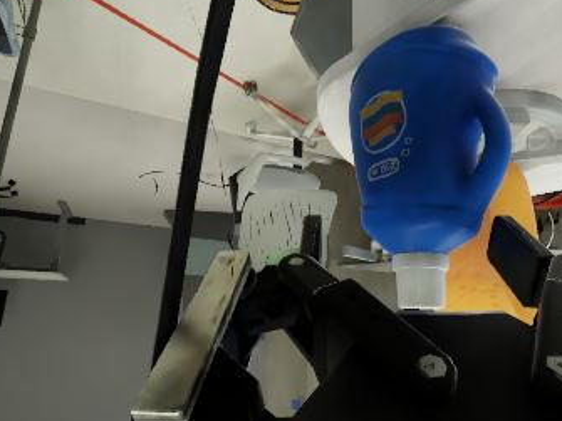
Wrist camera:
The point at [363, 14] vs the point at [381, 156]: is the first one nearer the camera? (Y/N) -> N
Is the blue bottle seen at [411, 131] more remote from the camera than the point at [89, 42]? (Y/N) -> N
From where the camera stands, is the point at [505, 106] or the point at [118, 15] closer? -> The point at [505, 106]
